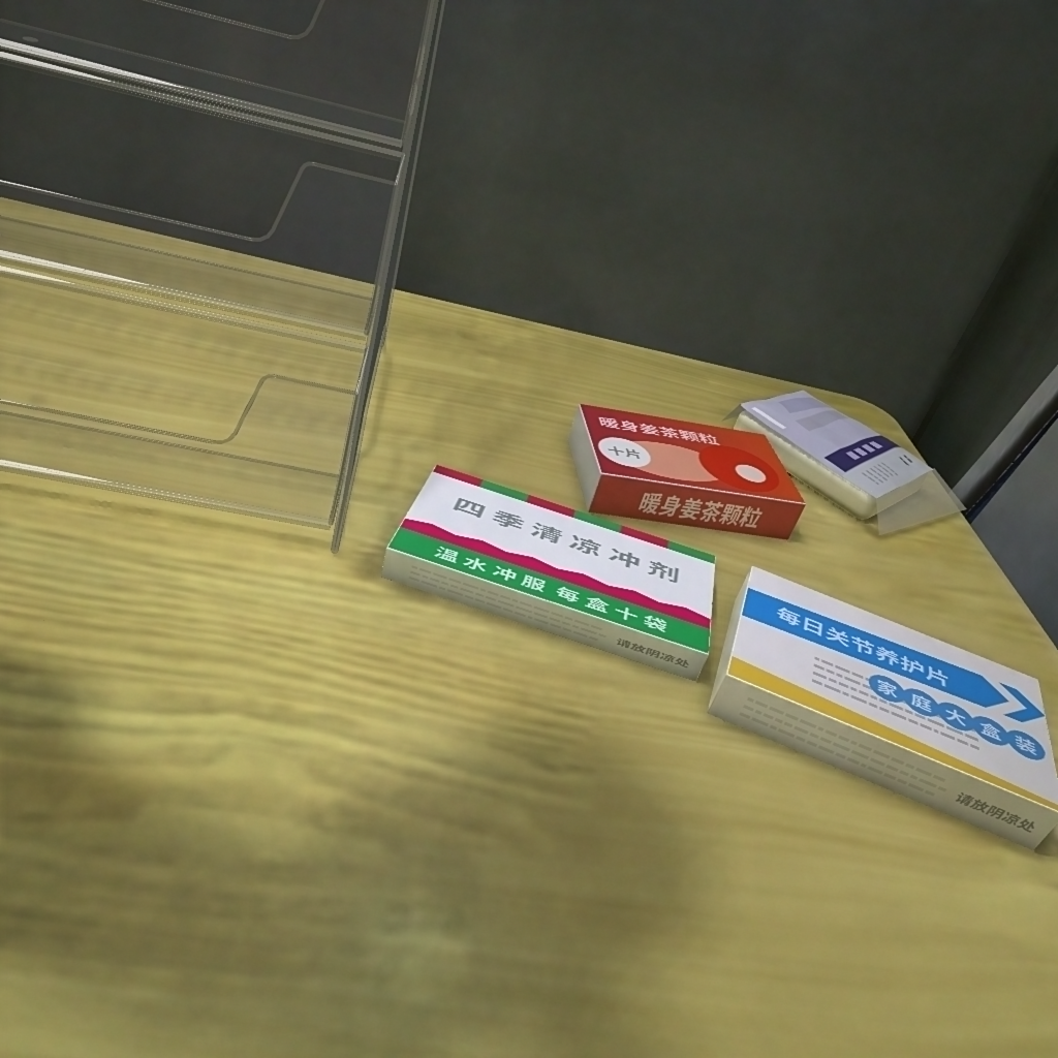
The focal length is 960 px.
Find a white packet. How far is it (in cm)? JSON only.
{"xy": [842, 467], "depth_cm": 52.6}
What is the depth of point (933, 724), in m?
0.36
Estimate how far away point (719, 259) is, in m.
0.63
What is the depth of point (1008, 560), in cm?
56.5
